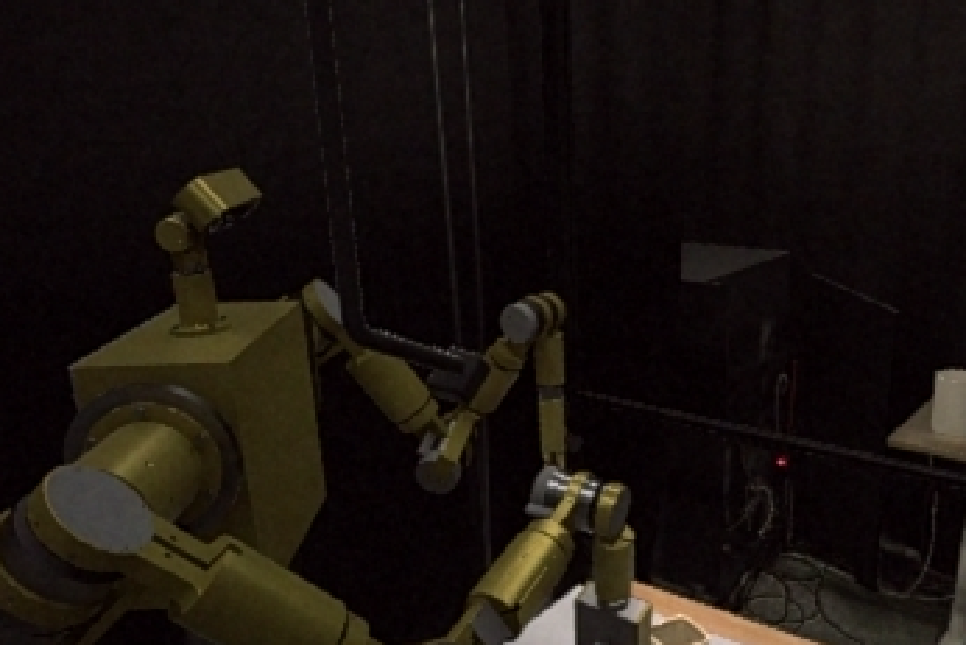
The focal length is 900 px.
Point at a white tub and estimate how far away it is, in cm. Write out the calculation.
Position in the image: (956, 400)
Endpoints: (952, 435), (958, 371)
Apparent size = sqrt((958 - 952)^2 + (435 - 371)^2) = 64 px
Physical size ≈ 16.5 cm
Distance = focal length * physical size / apparent size = 900 * 16.5 / 64 = 232.0 cm
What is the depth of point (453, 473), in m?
1.554
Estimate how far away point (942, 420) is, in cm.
218.8
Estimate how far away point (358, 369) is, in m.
1.500
